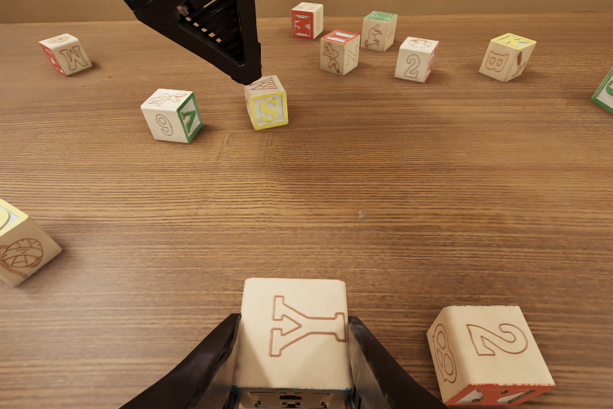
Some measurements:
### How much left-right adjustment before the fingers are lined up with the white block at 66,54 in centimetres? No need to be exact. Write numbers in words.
left by twenty-five centimetres

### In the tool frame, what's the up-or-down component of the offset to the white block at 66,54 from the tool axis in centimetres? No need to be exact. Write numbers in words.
up by eight centimetres

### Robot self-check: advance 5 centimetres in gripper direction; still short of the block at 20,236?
yes

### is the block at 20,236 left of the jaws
yes

